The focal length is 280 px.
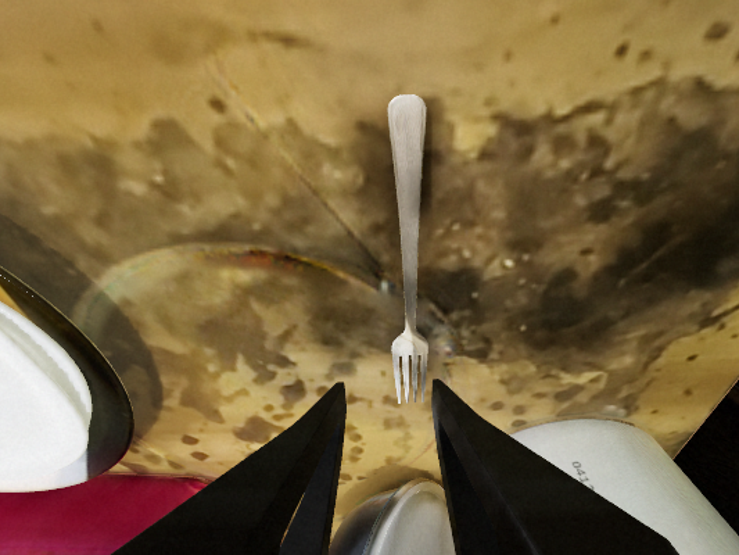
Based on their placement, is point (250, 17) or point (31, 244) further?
point (31, 244)

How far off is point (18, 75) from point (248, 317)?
14.0 cm

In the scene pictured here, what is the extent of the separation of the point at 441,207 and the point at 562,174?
2.41 inches

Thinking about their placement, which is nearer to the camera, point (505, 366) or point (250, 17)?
point (250, 17)

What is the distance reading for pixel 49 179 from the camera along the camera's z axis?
0.154 m

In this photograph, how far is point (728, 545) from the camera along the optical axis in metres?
0.147

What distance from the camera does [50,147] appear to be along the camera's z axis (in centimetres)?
14.6

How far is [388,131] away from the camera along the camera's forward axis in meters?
0.129

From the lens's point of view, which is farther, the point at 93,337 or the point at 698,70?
the point at 93,337

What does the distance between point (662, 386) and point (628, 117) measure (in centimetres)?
21.1

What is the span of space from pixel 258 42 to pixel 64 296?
0.615 feet

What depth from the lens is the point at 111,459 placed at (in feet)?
0.753

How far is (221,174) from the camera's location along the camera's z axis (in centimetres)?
14.5

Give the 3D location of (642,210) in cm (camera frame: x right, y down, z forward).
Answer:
(14.7, -3.6, 13.5)

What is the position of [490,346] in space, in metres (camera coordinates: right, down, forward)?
(0.086, 0.048, 0.189)

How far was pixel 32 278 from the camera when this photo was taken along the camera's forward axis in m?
0.184

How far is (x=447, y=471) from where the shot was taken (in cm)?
8.7

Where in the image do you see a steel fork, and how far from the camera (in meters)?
[405,150], 0.128 meters
